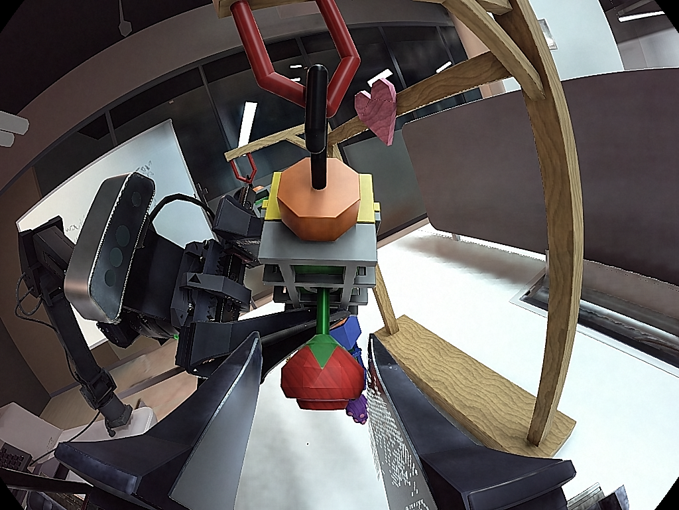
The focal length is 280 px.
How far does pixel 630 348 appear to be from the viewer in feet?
0.68

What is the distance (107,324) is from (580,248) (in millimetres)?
372

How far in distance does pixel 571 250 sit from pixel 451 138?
0.54 meters

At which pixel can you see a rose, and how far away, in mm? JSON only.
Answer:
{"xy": [308, 377], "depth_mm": 85}

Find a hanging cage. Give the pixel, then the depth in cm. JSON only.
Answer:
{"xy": [322, 208], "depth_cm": 7.9}

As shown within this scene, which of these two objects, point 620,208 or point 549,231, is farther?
point 620,208

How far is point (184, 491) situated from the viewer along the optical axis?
0.04 metres

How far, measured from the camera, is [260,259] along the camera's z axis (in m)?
0.09

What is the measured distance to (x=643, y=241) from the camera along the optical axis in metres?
0.24

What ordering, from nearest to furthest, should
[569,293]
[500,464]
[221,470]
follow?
1. [500,464]
2. [221,470]
3. [569,293]

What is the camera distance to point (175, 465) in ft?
0.13

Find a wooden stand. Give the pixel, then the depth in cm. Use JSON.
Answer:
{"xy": [461, 386], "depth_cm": 28.5}

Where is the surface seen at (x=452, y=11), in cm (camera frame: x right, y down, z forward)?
(4.1, -8.8, 6.8)

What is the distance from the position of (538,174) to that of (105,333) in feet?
2.19

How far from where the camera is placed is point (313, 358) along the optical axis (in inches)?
3.55

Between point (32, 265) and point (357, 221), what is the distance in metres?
0.48

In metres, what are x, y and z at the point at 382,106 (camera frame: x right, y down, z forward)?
(0.034, -0.116, 0.195)

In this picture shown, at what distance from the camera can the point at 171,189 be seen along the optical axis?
1.25 metres

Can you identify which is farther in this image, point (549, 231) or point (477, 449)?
point (549, 231)

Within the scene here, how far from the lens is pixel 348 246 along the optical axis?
0.292 feet
